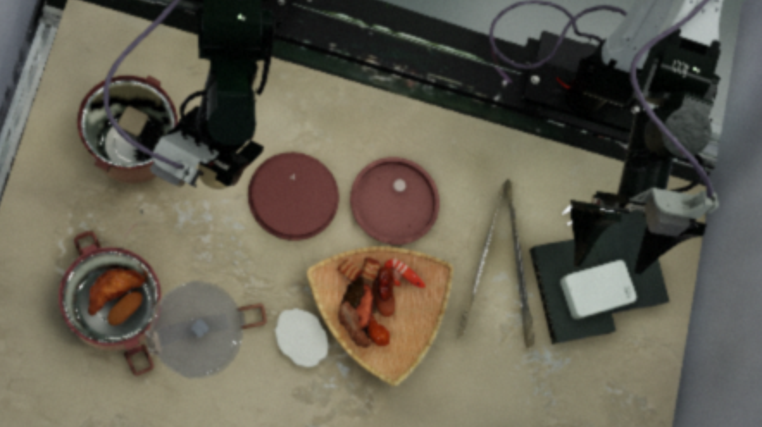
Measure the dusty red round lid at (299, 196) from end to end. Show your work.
True size ≈ 14.3 cm
Edges: (248, 196), (339, 196)
Size in the image = 339 − 248 = 91 px
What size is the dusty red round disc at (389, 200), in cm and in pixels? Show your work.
True size ≈ 14.4 cm
Edges: (350, 200), (439, 200)
Size in the image = 439 − 350 = 89 px
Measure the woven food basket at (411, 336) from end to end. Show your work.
True size ≈ 20.5 cm
Edges: (310, 287), (437, 329)
Size in the image = √((437 − 310)² + (329 − 287)²) = 134 px
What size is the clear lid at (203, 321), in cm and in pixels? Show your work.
True size ≈ 15.0 cm
Edges: (164, 366), (229, 293)
Size in the image = √((229 − 164)² + (366 − 293)²) = 98 px
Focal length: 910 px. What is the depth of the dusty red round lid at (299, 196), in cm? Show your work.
Distance = focal length × true size ÷ size in the image = 910 × 14.3 ÷ 91 = 143.0 cm
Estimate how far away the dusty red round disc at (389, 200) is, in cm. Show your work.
Distance = focal length × true size ÷ size in the image = 910 × 14.4 ÷ 89 = 147.2 cm
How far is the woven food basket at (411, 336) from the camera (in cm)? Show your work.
Distance = focal length × true size ÷ size in the image = 910 × 20.5 ÷ 134 = 139.2 cm
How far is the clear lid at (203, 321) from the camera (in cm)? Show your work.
Distance = focal length × true size ÷ size in the image = 910 × 15.0 ÷ 98 = 139.3 cm
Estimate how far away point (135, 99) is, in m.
1.38
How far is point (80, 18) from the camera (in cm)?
144.1
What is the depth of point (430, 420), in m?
1.40
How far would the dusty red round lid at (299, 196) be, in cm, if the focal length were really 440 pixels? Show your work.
Distance = focal length × true size ÷ size in the image = 440 × 14.3 ÷ 91 = 69.1 cm
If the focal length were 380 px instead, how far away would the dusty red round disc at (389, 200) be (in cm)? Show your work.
Distance = focal length × true size ÷ size in the image = 380 × 14.4 ÷ 89 = 61.5 cm
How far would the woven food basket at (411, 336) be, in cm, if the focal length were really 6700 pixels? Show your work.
Distance = focal length × true size ÷ size in the image = 6700 × 20.5 ÷ 134 = 1025.0 cm
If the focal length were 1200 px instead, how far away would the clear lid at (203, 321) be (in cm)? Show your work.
Distance = focal length × true size ÷ size in the image = 1200 × 15.0 ÷ 98 = 183.7 cm
